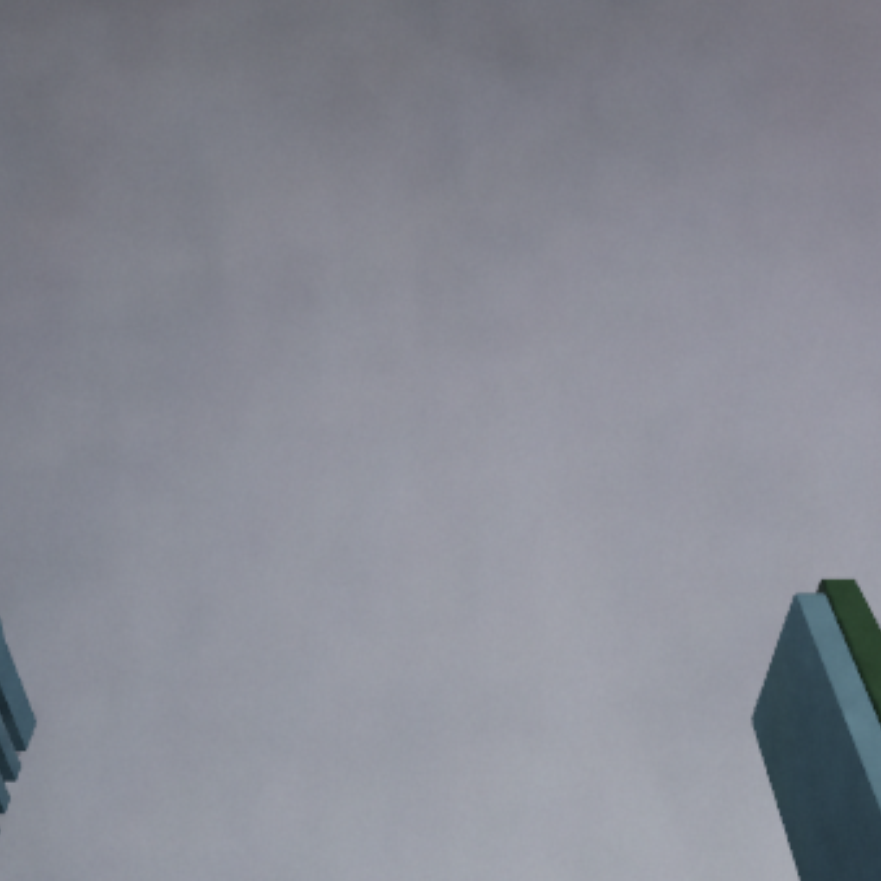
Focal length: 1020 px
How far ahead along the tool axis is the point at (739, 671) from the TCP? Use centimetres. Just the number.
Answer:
23.2
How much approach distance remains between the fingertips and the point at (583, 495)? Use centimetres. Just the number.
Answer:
29.3
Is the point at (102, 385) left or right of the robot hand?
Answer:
left
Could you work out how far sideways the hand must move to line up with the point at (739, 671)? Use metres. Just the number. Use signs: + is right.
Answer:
+0.157
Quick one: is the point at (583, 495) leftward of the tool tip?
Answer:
No.
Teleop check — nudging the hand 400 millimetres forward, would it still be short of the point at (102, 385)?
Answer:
No.
